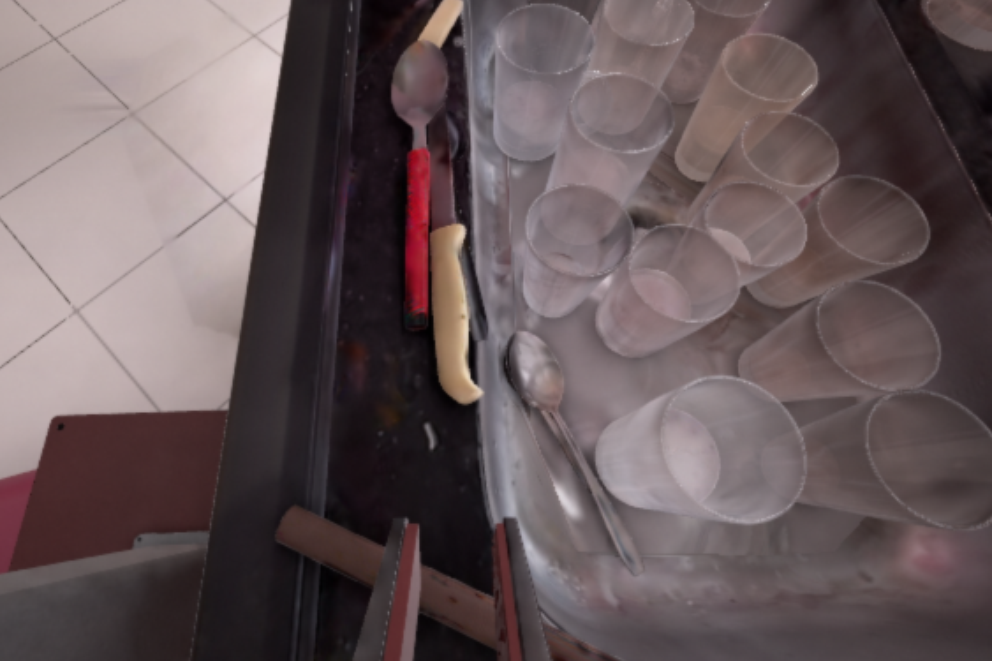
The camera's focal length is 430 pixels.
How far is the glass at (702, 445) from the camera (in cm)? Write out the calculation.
Actual span ≈ 11.7 cm
Edge pixels: (602, 431), (806, 460)
Span in the image = √((806 - 602)² + (460 - 431)²) = 206 px
Depth = focal length × actual span / span in the image = 430 × 11.7 / 206 = 24.4 cm
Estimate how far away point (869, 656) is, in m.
0.213
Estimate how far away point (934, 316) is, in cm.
31.1
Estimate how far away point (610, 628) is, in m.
0.244
